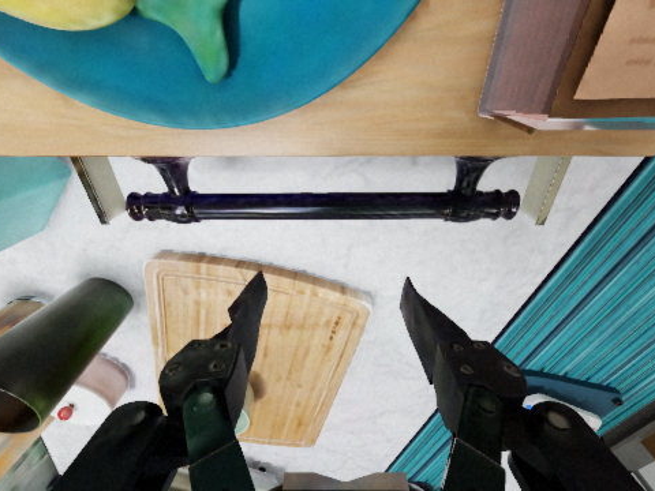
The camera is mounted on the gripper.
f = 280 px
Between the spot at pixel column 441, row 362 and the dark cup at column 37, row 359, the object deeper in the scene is the dark cup at column 37, row 359.
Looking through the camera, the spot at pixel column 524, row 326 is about 42.6 centimeters away.
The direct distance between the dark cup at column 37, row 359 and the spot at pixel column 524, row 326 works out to 60.9 centimeters.
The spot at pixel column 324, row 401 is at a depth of 48.6 centimeters.
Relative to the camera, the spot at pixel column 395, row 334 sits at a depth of 42.6 centimeters.
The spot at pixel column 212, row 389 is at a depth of 9.2 centimeters.
